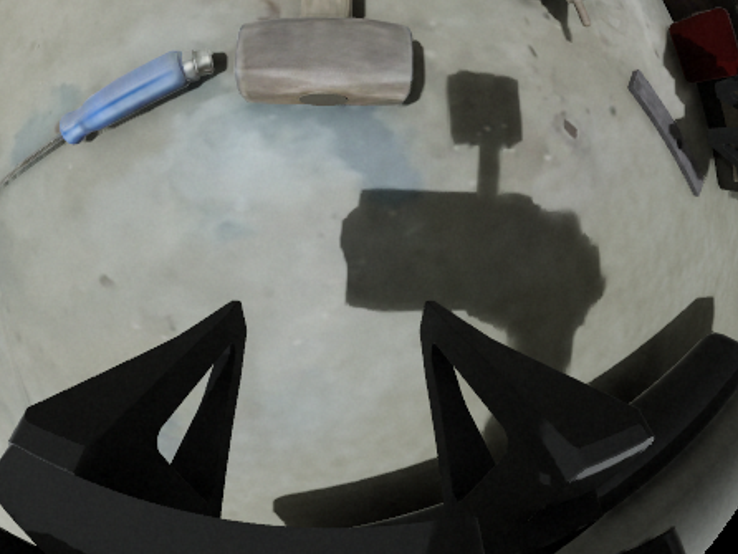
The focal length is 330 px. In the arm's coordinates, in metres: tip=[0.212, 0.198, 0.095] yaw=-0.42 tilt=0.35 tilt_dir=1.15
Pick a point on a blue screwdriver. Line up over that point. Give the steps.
Blue screwdriver: at (118, 96)
Going straight down, the gripper lands at: (333, 260)
Gap right in the picture ≈ -0.128 m
Gap up in the picture ≈ 0.103 m
Picture right, in the arm's axes = (cos(yaw), sin(yaw)) = (cos(-0.42), sin(-0.42)) = (0.913, -0.408)
Picture up, in the arm's axes = (-sin(yaw), cos(yaw)) = (0.408, 0.913)
Move = gap right × picture right + gap up × picture up = -0.128 × (0.913, -0.408) + 0.103 × (0.408, 0.913) = (-0.075, 0.146) m
Goal = tip + move = (0.212, 0.198) + (-0.075, 0.146) = (0.137, 0.344) m
Length of the move = √((-0.075)² + 0.146²) = 0.164 m
Already lined up (within 0.02 m)? 0.164 ≥ 0.02, so no
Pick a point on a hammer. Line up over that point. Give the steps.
Hammer: at (353, 53)
Going straight down, the gripper lands at: (333, 260)
Gap right in the picture ≈ 0.010 m
Gap up in the picture ≈ 0.108 m
Picture right, in the arm's axes = (cos(yaw), sin(yaw)) = (cos(-0.42), sin(-0.42)) = (0.913, -0.408)
Picture up, in the arm's axes = (-sin(yaw), cos(yaw)) = (0.408, 0.913)
Move = gap right × picture right + gap up × picture up = 0.010 × (0.913, -0.408) + 0.108 × (0.408, 0.913) = (0.053, 0.095) m
Goal = tip + move = (0.212, 0.198) + (0.053, 0.095) = (0.265, 0.293) m
Length of the move = √(0.053² + 0.095²) = 0.109 m
Already lined up (within 0.02 m)? 0.109 ≥ 0.02, so no
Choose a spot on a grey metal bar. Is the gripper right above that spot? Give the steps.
Grey metal bar: at (669, 131)
Going straight down, the gripper lands at: (333, 260)
Gap right in the picture ≈ 0.294 m
Gap up in the picture ≈ 0.113 m
Picture right, in the arm's axes = (cos(yaw), sin(yaw)) = (cos(-0.42), sin(-0.42)) = (0.913, -0.408)
Picture up, in the arm's axes = (-sin(yaw), cos(yaw)) = (0.408, 0.913)
Move = gap right × picture right + gap up × picture up = 0.294 × (0.913, -0.408) + 0.113 × (0.408, 0.913) = (0.315, -0.017) m
Goal = tip + move = (0.212, 0.198) + (0.315, -0.017) = (0.527, 0.181) m
Length of the move = √(0.315² + (-0.017)²) = 0.315 m
Lined up (within 0.02 m)? 0.315 ≥ 0.02, so no
